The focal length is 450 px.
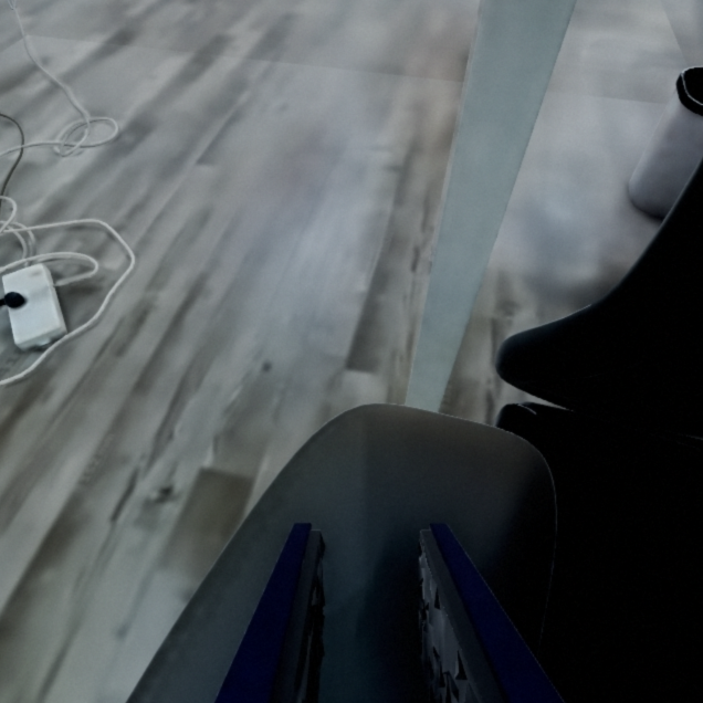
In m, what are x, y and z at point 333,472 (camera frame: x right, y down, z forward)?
(-0.006, 0.037, 0.136)

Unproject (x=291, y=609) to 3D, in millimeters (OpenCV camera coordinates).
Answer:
(-8, 36, 62)

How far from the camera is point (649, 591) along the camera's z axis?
28.2cm

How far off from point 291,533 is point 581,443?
320 mm

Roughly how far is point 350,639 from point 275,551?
2.9 cm

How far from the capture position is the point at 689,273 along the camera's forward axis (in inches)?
7.56

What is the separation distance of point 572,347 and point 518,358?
0.048 metres

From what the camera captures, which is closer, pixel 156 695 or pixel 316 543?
pixel 316 543

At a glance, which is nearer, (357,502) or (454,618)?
(454,618)

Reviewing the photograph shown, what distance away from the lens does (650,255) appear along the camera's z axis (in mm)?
206

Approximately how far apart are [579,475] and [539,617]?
24.2 centimetres

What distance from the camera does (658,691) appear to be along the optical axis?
252mm

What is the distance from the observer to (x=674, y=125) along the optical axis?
1035 millimetres

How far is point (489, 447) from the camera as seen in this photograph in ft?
0.464

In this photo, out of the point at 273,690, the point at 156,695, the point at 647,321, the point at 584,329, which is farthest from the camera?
the point at 584,329

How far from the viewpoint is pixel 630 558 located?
0.293 m

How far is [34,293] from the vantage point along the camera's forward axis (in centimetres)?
99.7

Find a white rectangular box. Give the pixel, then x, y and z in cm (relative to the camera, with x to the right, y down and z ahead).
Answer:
[31,298], at (-70.8, -11.5, 98.7)
